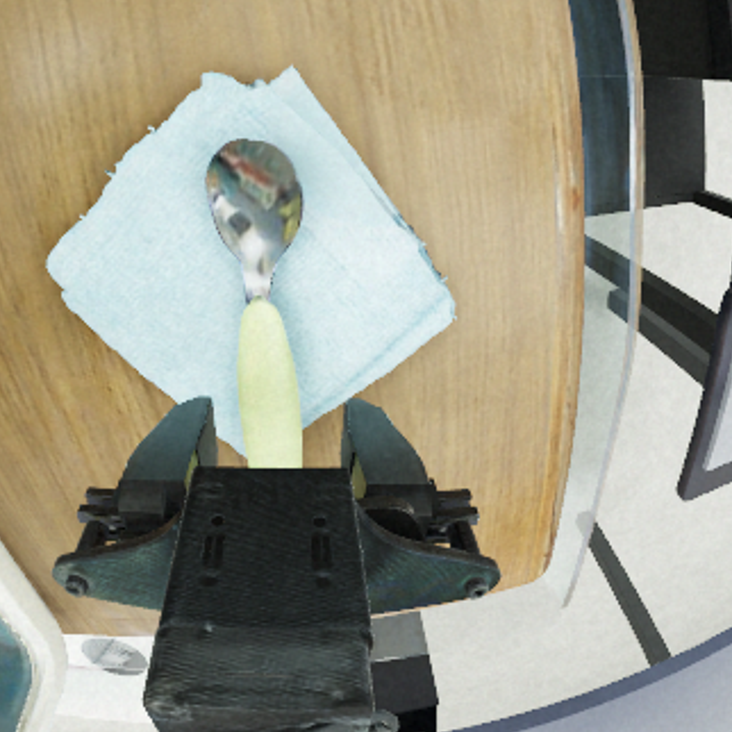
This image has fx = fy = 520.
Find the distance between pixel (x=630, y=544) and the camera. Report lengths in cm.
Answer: ~144.5 centimetres
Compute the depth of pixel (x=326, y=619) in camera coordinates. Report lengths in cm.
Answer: ~6.4 centimetres
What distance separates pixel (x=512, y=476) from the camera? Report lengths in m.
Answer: ~0.242 metres
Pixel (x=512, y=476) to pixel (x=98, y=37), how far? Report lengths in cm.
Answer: ~25.1 centimetres
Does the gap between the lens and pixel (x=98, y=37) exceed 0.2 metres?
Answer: no
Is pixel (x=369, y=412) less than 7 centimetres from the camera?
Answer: no
